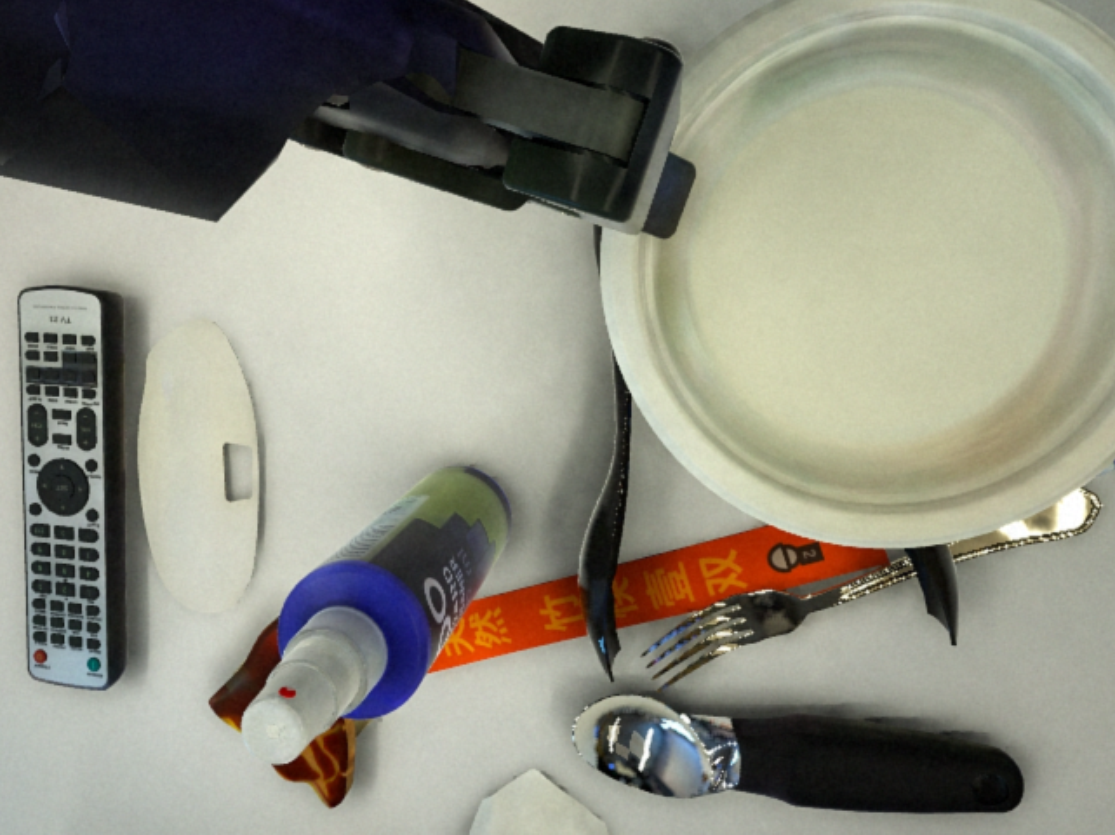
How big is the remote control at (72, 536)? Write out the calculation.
Physical size ≈ 20.4 cm
Endpoints: (71, 285), (74, 686)
Size in pixels = √((74 - 71)² + (686 - 285)²) = 401 px
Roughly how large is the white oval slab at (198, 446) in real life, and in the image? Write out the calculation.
Physical size ≈ 14.9 cm
Endpoints: (198, 320), (198, 610)
Size in pixels = 610 - 320 = 290 px
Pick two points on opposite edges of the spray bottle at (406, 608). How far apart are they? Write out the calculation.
Physical size ≈ 4.7 cm
Endpoints: (344, 544), (443, 647)
Size in pixels = √((443 - 344)² + (647 - 544)²) = 143 px
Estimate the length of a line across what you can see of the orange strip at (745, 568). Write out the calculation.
Physical size ≈ 2.6 cm
Endpoints: (737, 534), (751, 591)
Size in pixels = √((751 - 737)² + (591 - 534)²) = 59 px
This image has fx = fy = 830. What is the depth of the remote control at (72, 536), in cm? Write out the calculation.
Distance = focal length × physical size / size in pixels = 830 × 20.4 / 401 = 42.2 cm
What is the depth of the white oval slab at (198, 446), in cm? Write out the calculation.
Distance = focal length × physical size / size in pixels = 830 × 14.9 / 290 = 42.6 cm
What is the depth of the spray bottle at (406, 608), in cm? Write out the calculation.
Distance = focal length × physical size / size in pixels = 830 × 4.7 / 143 = 27.3 cm
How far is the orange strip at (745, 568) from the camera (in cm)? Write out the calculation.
Distance = focal length × physical size / size in pixels = 830 × 2.6 / 59 = 36.6 cm
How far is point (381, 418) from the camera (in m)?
0.40
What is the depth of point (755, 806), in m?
0.38
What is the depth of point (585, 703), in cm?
38.9
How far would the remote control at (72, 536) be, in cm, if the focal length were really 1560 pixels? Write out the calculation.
Distance = focal length × physical size / size in pixels = 1560 × 20.4 / 401 = 79.4 cm
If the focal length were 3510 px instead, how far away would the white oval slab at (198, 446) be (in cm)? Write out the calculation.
Distance = focal length × physical size / size in pixels = 3510 × 14.9 / 290 = 180.3 cm
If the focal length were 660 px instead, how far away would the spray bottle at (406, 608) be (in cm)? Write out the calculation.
Distance = focal length × physical size / size in pixels = 660 × 4.7 / 143 = 21.7 cm
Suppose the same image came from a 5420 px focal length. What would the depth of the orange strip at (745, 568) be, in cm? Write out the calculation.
Distance = focal length × physical size / size in pixels = 5420 × 2.6 / 59 = 238.8 cm
